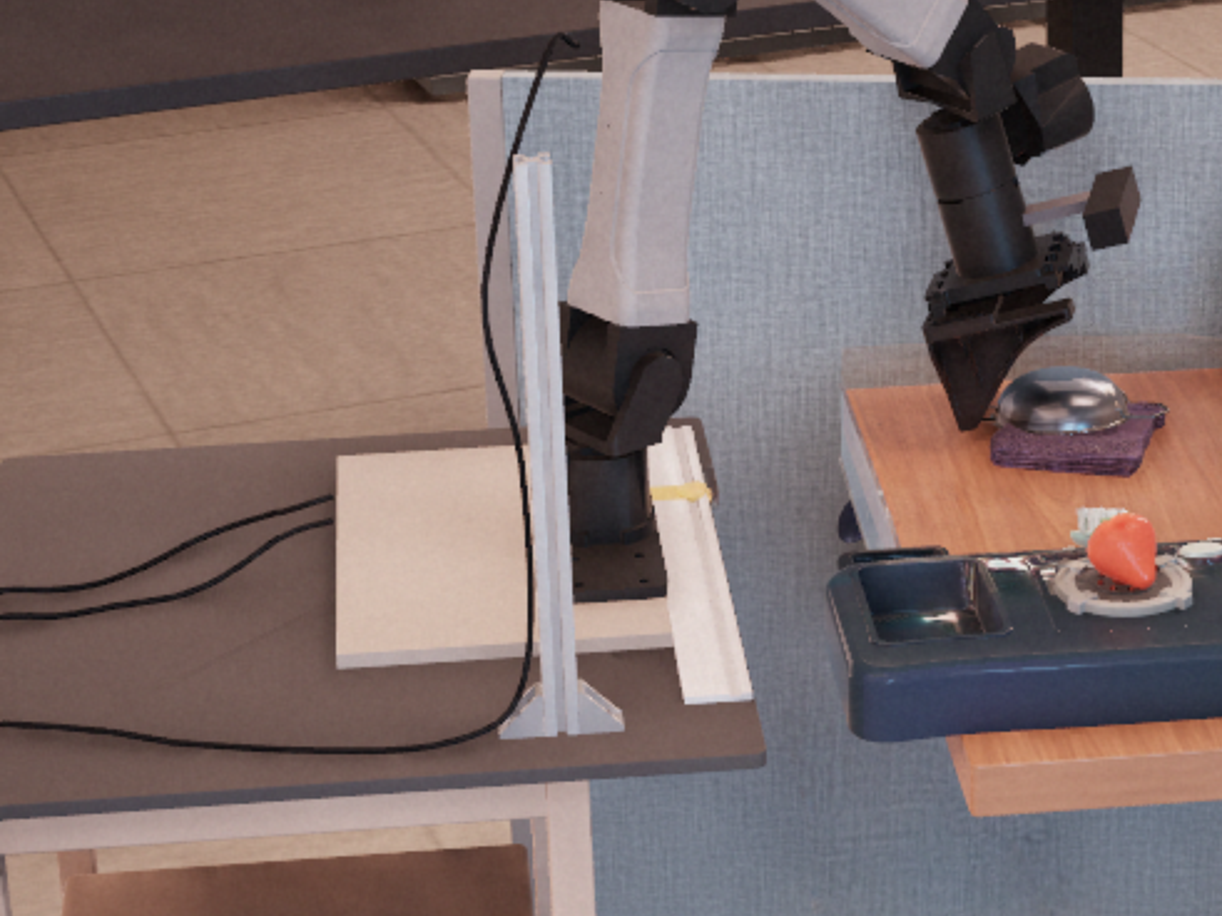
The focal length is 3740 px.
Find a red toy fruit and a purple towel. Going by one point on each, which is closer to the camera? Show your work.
Red toy fruit: pixel (1126, 546), depth ≈ 218.1 cm
Purple towel: pixel (1123, 451), depth ≈ 248.2 cm
Comparison: 218.1 < 248.2
Answer: red toy fruit
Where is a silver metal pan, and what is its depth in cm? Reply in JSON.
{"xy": [1071, 392], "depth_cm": 251.9}
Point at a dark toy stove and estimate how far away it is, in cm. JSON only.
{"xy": [902, 613], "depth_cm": 224.8}
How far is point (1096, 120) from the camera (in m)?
2.638
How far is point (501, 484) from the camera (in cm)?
247.6
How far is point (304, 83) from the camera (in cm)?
338.5
